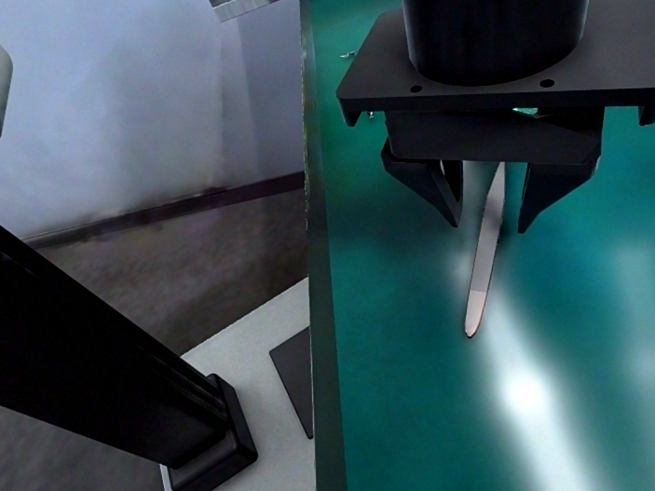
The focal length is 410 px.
Camera distance of the tweezers seen at [488, 228]? 9.0 inches.
Quick one: point [502, 156] or point [25, 381], which is farther out from the camera? Point [25, 381].
Point [637, 211] nearer to the lens than point [10, 72]? Yes.
Depth comparison between point [74, 425] and point [25, 390]: which is farther? Point [74, 425].
Tell me the distance between the camera and point [553, 102]. 4.9 inches.
What is the direct line distance between the tweezers seen at [488, 228] and point [74, 425]? 21.0 inches.
